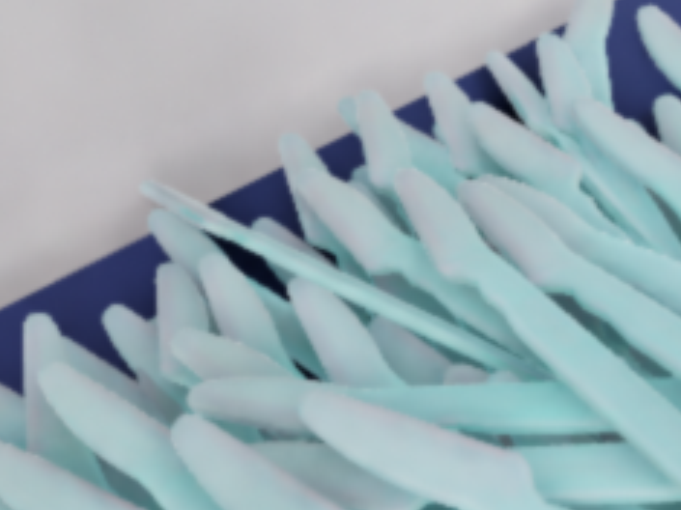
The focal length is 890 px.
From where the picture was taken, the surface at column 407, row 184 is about 8.6 inches away.
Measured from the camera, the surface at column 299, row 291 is 8.3 inches away.
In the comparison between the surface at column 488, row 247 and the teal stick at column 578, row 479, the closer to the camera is the teal stick at column 578, row 479.
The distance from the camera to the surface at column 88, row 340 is 9.2 inches.
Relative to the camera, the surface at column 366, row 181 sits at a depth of 9.5 inches.
